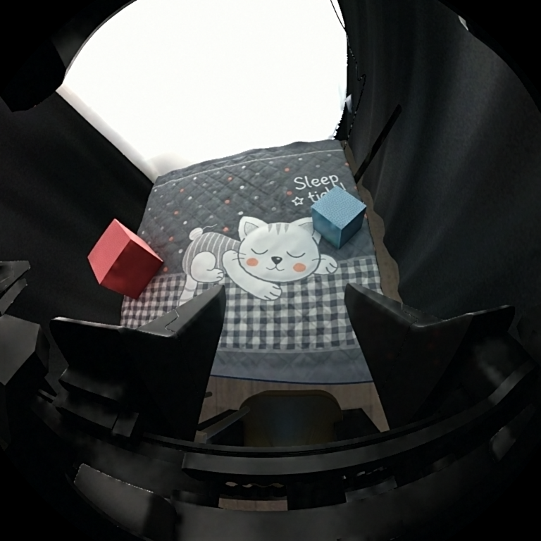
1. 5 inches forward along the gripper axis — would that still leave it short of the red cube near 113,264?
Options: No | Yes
Yes
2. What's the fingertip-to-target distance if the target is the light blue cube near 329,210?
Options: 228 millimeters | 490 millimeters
228 millimeters
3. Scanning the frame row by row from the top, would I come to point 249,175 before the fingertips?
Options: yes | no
yes
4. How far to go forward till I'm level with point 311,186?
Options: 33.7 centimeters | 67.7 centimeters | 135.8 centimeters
33.7 centimeters
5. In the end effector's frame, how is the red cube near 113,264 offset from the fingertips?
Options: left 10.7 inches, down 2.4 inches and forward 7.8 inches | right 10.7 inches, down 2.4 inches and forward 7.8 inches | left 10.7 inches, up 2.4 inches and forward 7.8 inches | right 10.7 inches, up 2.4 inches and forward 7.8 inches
left 10.7 inches, down 2.4 inches and forward 7.8 inches
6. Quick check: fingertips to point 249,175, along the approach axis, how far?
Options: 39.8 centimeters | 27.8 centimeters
39.8 centimeters
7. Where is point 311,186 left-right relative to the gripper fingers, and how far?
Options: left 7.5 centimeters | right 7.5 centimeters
right 7.5 centimeters
